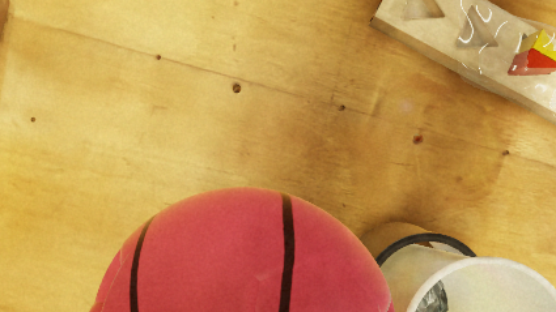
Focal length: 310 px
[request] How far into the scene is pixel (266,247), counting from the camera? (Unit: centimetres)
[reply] Around 8.4 cm
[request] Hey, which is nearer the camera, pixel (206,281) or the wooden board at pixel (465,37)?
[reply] Pixel (206,281)
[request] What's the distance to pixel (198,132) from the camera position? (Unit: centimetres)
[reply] Around 25.6 cm
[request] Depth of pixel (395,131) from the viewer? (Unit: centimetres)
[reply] Around 26.7 cm
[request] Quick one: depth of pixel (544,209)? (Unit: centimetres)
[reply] Around 27.1 cm
